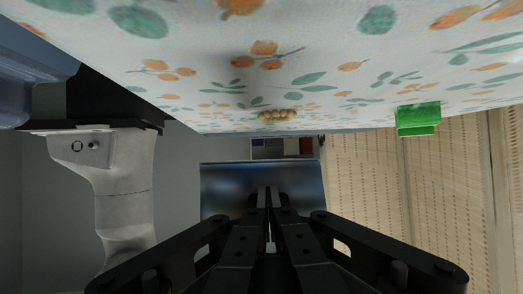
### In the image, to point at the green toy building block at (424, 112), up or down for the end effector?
Up

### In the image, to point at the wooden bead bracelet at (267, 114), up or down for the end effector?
Up

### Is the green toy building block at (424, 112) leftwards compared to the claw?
No

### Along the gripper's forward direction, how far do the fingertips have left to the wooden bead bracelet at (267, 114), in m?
Approximately 0.240 m

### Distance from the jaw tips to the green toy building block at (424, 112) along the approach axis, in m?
Approximately 0.247 m

